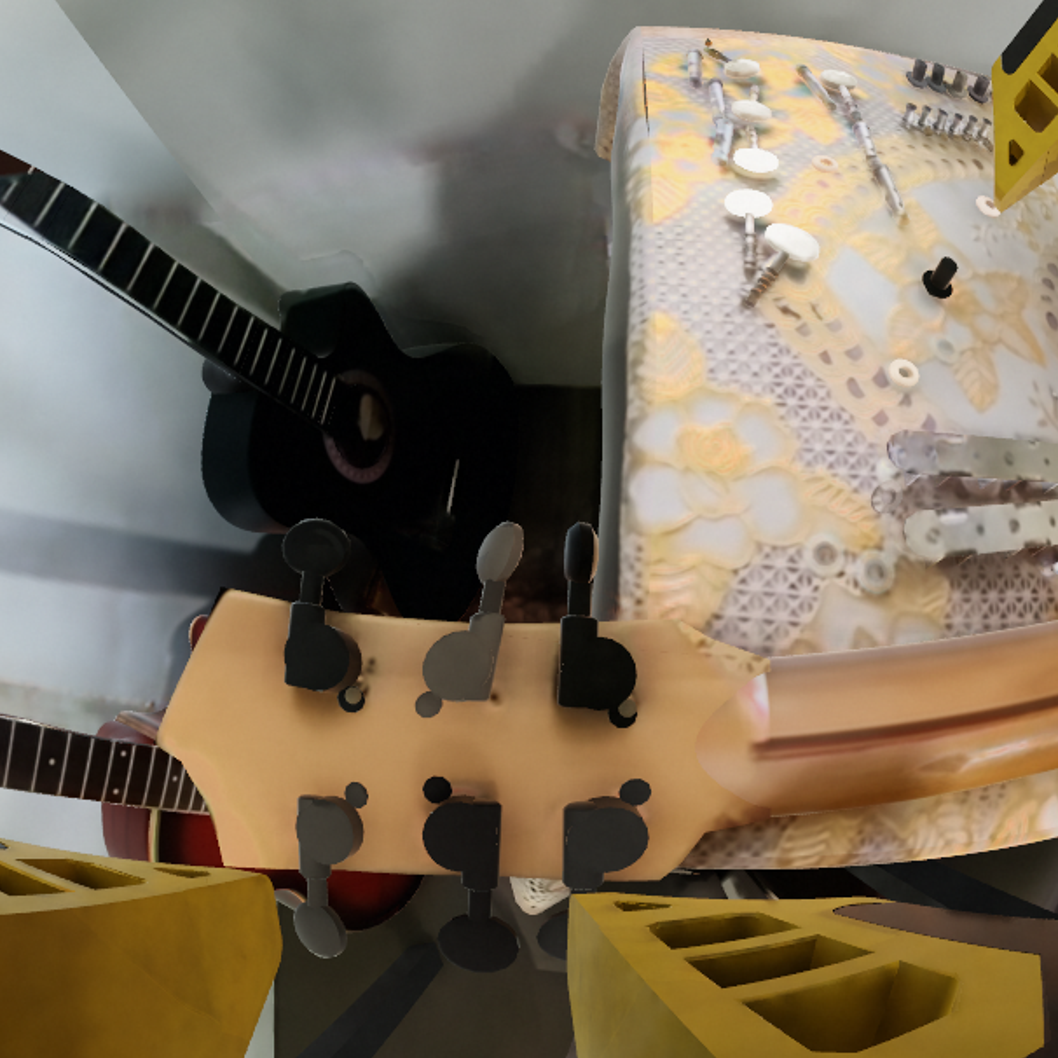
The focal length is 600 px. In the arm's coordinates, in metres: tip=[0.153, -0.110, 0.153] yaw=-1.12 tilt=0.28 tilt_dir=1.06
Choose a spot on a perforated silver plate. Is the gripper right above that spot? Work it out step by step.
Perforated silver plate: pixel (924, 528)
Where the gripper would land: (513, 826)
Error right in the picture: about 0.122 m
Error up in the picture: about 0.074 m
Picture right, in the arm's axes = (cos(yaw), sin(yaw)) = (cos(-1.12), sin(-1.12)) = (0.436, -0.900)
Picture up, in the arm's axes = (-sin(yaw), cos(yaw)) = (0.900, 0.436)
Move = error right * picture right + error up * picture up = 0.122 * (0.436, -0.900) + 0.074 * (0.900, 0.436) = (0.120, -0.078) m
Target = tip + move = (0.153, -0.110) + (0.120, -0.078) = (0.273, -0.188) m
Length of the move = sqrt(0.120^2 + (-0.078)^2) = 0.143 m
Lined up (within 0.02 m)? 0.143 >= 0.02, so no
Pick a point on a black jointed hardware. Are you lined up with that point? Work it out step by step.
Black jointed hardware: pixel (474, 941)
Where the gripper would land: (513, 826)
Error right in the picture: about -0.008 m
Error up in the picture: about -0.028 m
Picture right, in the arm's axes = (cos(yaw), sin(yaw)) = (cos(-1.12), sin(-1.12)) = (0.436, -0.900)
Picture up, in the arm's axes = (-sin(yaw), cos(yaw)) = (0.900, 0.436)
Move = error right * picture right + error up * picture up = -0.008 * (0.436, -0.900) + (-0.028) * (0.900, 0.436) = (-0.029, -0.005) m
Target = tip + move = (0.153, -0.110) + (-0.029, -0.005) = (0.124, -0.115) m
Length of the move = sqrt((-0.029)^2 + (-0.005)^2) = 0.029 m
Lined up (within 0.02 m)? 0.029 >= 0.02, so no
